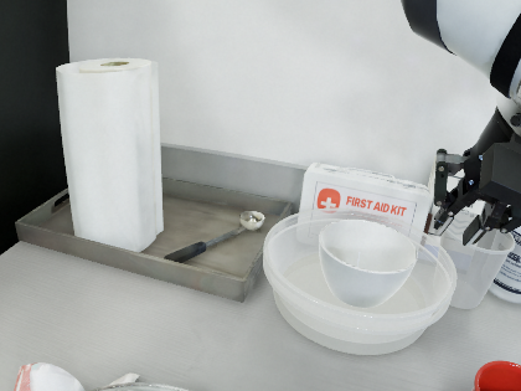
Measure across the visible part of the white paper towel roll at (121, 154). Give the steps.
True size ~ 14.7 cm
Edges: (64, 156), (160, 153)
Size in pixels = sqrt((160 - 64)**2 + (156 - 153)**2) = 96 px
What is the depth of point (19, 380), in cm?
42.1
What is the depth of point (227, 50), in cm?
71.7
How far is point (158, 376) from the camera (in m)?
0.500
